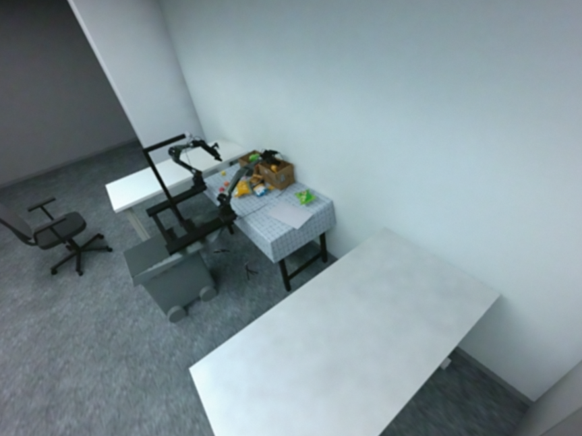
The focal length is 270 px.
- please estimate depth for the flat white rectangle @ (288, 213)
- ~2.14 m.
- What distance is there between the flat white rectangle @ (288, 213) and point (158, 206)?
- ~1.17 m.
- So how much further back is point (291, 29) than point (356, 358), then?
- ~0.33 m.
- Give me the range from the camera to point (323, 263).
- ~2.69 m.
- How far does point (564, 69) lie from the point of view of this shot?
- ~0.83 m.
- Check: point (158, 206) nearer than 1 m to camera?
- No.
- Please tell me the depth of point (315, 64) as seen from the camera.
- ~1.60 m.
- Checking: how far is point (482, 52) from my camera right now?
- ~0.96 m.
